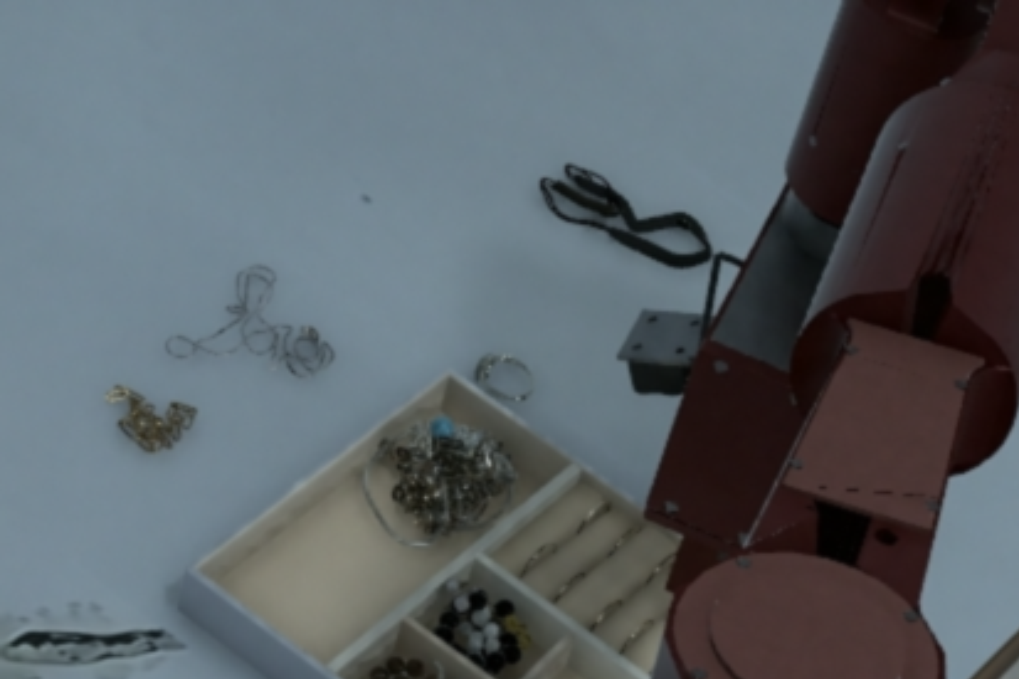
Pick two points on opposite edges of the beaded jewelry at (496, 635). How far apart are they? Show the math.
Real span ≈ 3.2 cm
Edge pixels: (451, 603), (522, 654)
Span in pixels = sqrt((522 - 451)^2 + (654 - 603)^2) = 87 px
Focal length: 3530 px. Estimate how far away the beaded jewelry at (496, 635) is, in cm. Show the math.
Distance from the camera = focal length * real span / span in pixels = 3530 * 3.2 / 87 = 129.8 cm
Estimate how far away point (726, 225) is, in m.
1.486
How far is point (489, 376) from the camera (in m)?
1.390
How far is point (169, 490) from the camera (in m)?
1.307
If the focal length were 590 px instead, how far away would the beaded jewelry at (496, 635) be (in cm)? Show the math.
Distance from the camera = focal length * real span / span in pixels = 590 * 3.2 / 87 = 21.7 cm
